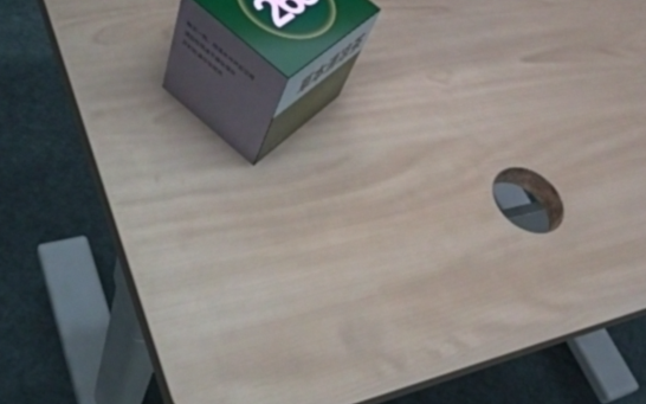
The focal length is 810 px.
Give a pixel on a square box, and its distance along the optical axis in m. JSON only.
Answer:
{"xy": [257, 15], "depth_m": 0.411}

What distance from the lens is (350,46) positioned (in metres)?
0.445

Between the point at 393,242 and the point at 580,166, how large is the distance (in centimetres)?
15.9

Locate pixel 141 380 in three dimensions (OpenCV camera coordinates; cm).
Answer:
(-16.6, 16.4, 74.1)

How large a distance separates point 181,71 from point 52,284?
23.09 inches

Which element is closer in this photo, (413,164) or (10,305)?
(413,164)

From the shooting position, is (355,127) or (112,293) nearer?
(355,127)

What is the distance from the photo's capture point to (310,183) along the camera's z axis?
1.509 feet

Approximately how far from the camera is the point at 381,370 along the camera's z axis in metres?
0.410

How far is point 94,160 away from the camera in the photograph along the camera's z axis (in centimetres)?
42.9

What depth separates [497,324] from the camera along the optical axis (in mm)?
446

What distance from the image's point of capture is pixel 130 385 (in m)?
0.740

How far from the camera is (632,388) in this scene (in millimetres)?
1124

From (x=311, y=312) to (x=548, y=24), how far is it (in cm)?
32.2

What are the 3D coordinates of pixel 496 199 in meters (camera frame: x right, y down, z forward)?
(0.265, -0.004, 1.240)

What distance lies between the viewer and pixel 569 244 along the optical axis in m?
0.494

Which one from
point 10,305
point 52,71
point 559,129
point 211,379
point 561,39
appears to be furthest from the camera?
point 52,71

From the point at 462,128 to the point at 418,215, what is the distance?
8.1 cm
